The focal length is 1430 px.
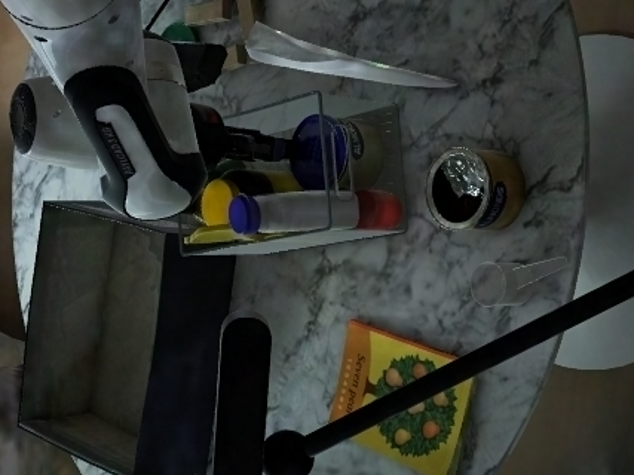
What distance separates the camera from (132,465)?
1.801 m

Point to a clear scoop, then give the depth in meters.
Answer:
(518,279), 1.440 meters

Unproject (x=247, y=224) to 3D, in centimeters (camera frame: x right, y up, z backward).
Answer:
(-7.3, 1.3, -149.1)

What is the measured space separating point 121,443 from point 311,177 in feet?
1.722

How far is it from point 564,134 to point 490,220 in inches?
4.49

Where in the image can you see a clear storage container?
(351, 221)

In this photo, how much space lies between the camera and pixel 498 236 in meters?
1.496

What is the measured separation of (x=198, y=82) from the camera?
1460 millimetres

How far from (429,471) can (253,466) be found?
2.278 feet

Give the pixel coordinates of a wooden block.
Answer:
(192, 15)

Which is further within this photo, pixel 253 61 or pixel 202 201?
pixel 253 61

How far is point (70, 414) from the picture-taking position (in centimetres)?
198.8

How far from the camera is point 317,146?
159.4cm

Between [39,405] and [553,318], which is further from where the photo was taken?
[39,405]

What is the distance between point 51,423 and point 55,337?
118mm

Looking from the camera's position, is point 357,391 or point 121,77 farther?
point 357,391

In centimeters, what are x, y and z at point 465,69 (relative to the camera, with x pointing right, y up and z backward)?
(15.9, 18.1, -153.3)

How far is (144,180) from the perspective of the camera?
1.287m

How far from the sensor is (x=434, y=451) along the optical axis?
152.9 cm

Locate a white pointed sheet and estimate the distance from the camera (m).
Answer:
[290, 52], 1.388 m

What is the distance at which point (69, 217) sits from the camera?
1929mm

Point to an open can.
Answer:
(499, 192)
